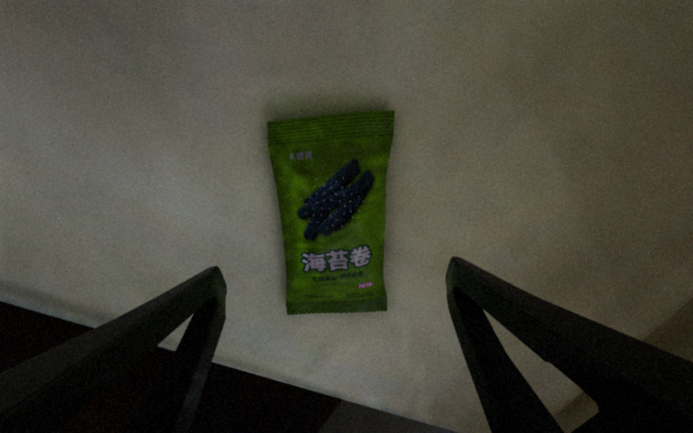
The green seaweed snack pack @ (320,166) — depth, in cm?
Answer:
It's about 13.9 centimetres away.
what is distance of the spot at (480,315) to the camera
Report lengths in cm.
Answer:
Somewhere near 8.7 centimetres.
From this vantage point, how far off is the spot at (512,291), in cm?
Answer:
Roughly 6.9 centimetres from the viewpoint.
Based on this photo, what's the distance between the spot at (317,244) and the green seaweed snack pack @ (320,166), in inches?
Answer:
Looks like 2.0 inches.
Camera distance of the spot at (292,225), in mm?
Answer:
150 millimetres, roughly.
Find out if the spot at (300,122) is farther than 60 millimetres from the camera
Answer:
Yes
